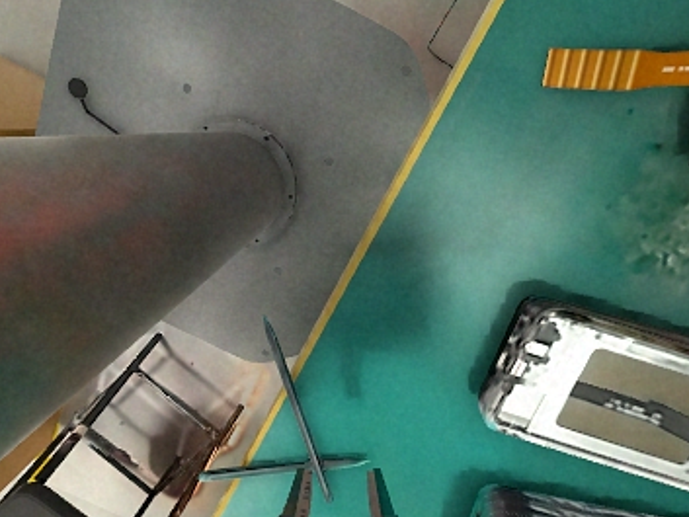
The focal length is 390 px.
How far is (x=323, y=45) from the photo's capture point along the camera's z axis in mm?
515

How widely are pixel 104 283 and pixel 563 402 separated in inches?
9.67

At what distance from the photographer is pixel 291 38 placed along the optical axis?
516mm

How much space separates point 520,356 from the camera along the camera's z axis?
0.192 metres

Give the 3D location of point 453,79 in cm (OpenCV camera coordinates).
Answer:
(5.0, -8.4, 17.7)

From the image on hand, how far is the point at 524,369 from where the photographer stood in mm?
195

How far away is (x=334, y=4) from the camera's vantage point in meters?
0.498

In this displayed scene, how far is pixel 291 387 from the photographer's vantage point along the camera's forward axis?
23.7 cm

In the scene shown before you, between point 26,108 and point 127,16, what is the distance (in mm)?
347

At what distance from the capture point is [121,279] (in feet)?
0.705

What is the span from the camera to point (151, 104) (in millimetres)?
561

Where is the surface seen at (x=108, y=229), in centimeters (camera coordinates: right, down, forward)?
(-13.0, -1.7, 21.2)

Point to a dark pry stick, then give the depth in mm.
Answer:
(324,484), 253 mm

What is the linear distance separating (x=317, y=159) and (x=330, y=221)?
9.6 cm

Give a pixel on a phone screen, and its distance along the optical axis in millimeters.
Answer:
(666, 398), 195 millimeters

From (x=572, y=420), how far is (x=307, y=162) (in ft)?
1.523
